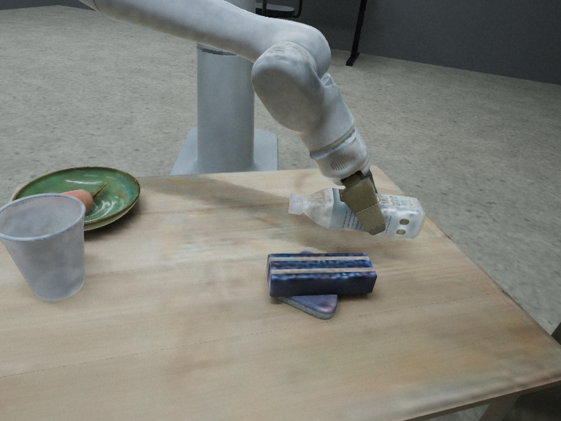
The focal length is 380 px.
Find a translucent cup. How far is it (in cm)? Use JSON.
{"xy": [26, 232], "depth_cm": 51.8}
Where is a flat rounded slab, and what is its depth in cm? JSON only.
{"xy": [319, 308], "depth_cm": 53.4}
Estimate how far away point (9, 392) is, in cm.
41.3
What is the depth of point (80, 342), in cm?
47.2
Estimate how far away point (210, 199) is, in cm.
76.9
